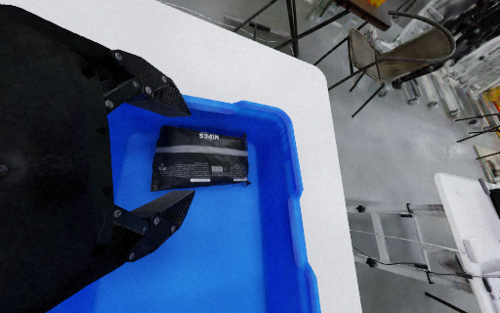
Work out how much the end effector should move sideways and vertically to point at the spot at pixel (167, 16).
Shift it 0.09 m left and 0.26 m up.
What's the distance from the claw tips to the black packet at (197, 163)?
Approximately 0.02 m.
Which of the spot at pixel (253, 99) and the spot at pixel (306, 133) is closer to the fingertips of the robot arm?
Pretty sure it's the spot at pixel (253, 99).
How far does the camera sit from the spot at pixel (167, 16)?
Roughly 0.30 m from the viewpoint.
